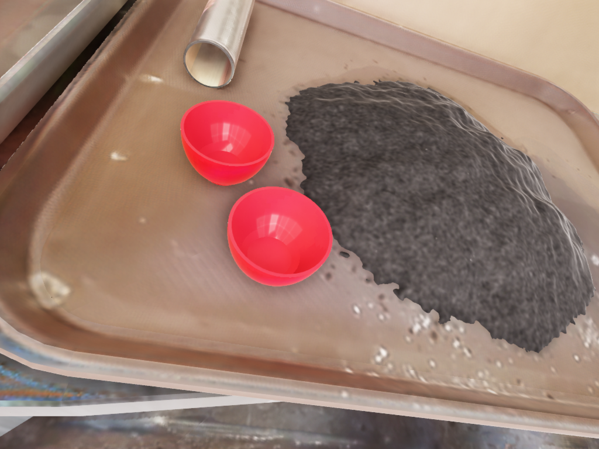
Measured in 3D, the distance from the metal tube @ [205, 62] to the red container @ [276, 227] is 12.9 cm.
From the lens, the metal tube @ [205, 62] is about 21.3 cm away.
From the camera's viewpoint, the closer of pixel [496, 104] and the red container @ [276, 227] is the red container @ [276, 227].
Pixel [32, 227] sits 12.7 cm from the camera.
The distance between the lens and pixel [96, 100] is 16.3 cm.
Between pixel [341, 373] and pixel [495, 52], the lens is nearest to pixel [341, 373].
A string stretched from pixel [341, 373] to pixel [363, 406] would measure 1.5 cm.
